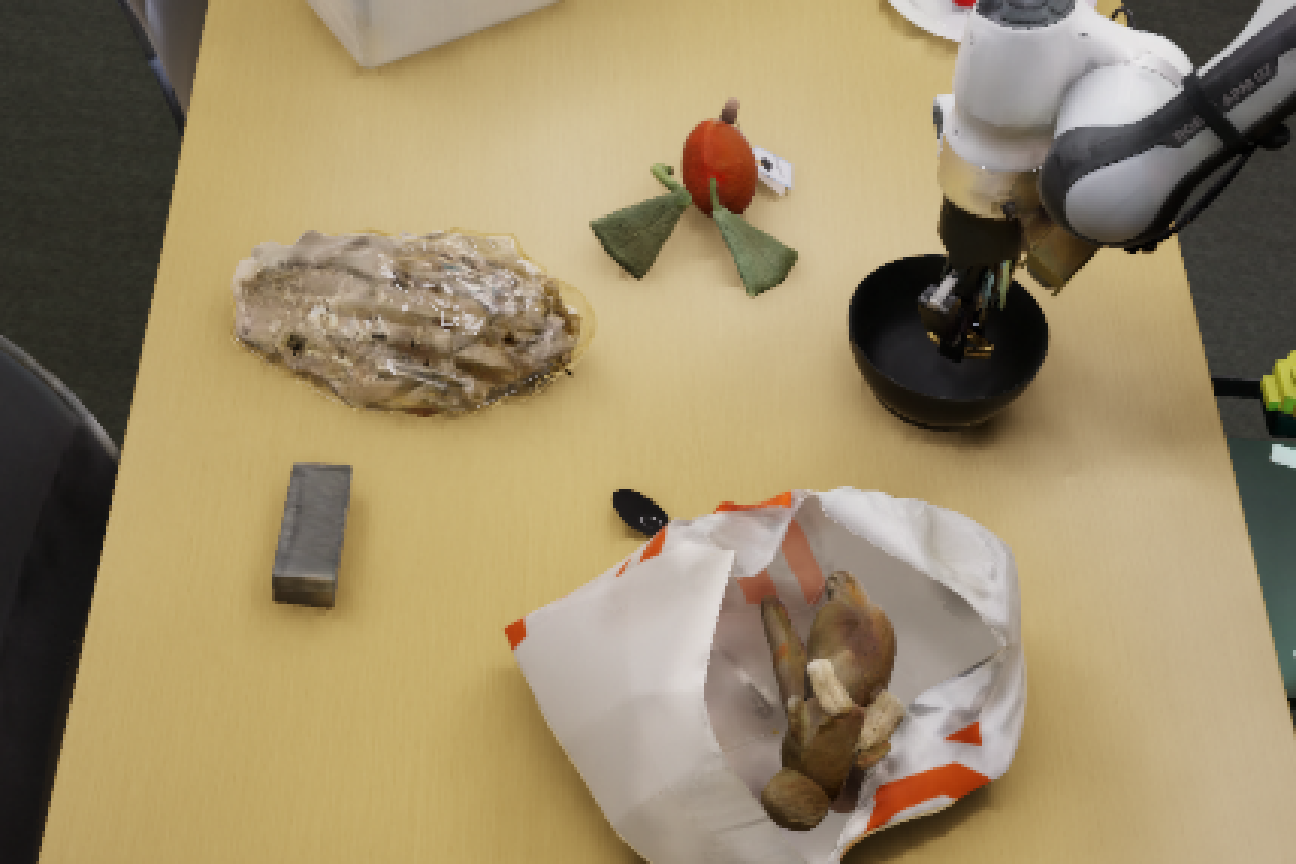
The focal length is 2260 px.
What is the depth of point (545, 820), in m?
1.604
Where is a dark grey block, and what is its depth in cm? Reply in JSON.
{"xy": [303, 530], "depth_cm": 171.4}
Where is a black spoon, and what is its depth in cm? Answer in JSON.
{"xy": [641, 512], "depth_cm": 179.5}
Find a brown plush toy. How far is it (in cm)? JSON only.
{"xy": [856, 681], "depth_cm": 157.2}
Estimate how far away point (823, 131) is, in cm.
213.3
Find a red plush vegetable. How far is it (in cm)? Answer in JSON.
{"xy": [738, 170], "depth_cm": 199.1}
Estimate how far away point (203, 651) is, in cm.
167.4
